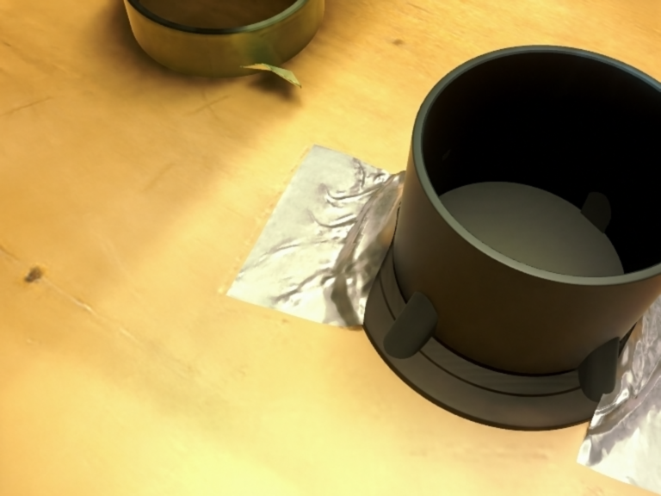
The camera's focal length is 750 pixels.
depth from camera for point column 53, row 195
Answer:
264mm
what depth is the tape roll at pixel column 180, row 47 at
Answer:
285mm
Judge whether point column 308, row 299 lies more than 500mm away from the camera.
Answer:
no
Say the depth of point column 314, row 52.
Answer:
306mm
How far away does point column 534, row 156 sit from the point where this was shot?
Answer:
255mm
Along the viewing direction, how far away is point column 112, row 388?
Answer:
226mm
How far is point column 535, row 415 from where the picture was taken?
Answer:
222mm
